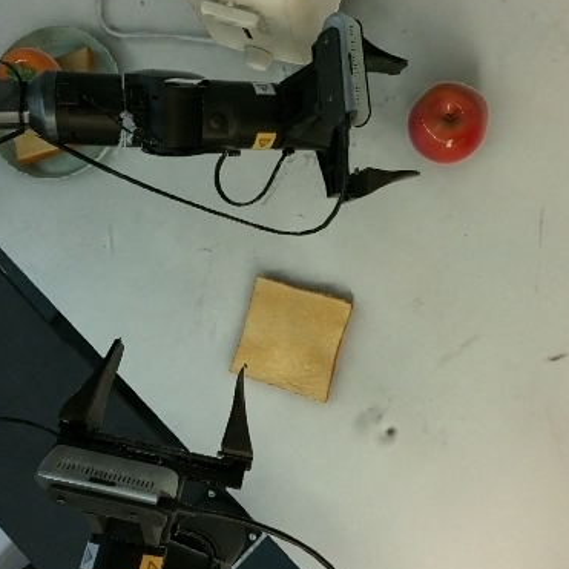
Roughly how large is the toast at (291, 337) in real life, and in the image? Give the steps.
Physical size ≈ 11.1 cm
Endpoints: (277, 386), (306, 290)
Size in pixels = √((306 - 277)² + (386 - 290)²) = 100 px
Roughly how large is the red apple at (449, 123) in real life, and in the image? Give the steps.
Physical size ≈ 7.7 cm
Endpoints: (421, 95), (476, 150)
Size in pixels = √((476 - 421)² + (150 - 95)²) = 78 px
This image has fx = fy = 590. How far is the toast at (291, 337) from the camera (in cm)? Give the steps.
Depth = focal length × physical size / size in pixels = 590 × 11.1 / 100 = 65.5 cm
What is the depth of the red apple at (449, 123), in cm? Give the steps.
Depth = focal length × physical size / size in pixels = 590 × 7.7 / 78 = 58.2 cm
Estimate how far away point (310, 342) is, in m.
0.65
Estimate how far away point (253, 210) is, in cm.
67.9
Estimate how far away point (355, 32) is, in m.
0.46
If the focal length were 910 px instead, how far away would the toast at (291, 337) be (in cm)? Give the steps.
Depth = focal length × physical size / size in pixels = 910 × 11.1 / 100 = 101.0 cm
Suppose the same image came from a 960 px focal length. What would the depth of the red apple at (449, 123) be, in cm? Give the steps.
Depth = focal length × physical size / size in pixels = 960 × 7.7 / 78 = 94.8 cm
